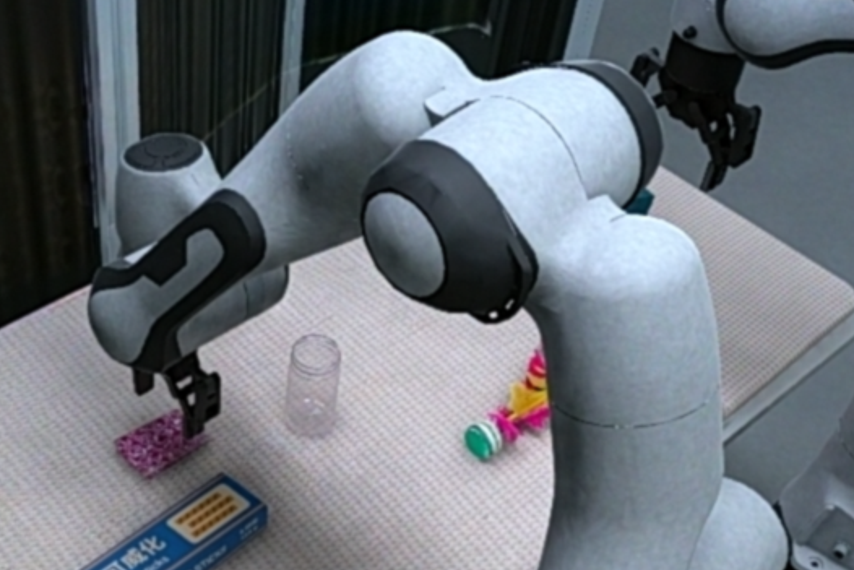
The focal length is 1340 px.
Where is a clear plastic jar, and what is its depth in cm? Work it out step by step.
Pixel: (322, 388)
Endpoints: (306, 434), (318, 334)
Size in the image = √((318 - 306)² + (434 - 334)²) = 101 px
Actual size ≈ 11.4 cm
Distance from the camera = focal length × actual size / size in the image = 1340 × 11.4 / 101 = 151.2 cm
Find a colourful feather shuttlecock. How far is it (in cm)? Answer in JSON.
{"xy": [486, 444], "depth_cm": 146.8}
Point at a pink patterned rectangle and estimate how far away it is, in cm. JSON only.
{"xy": [161, 447], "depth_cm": 144.8}
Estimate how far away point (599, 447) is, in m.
0.831
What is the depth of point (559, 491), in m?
0.887
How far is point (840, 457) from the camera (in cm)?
136.8
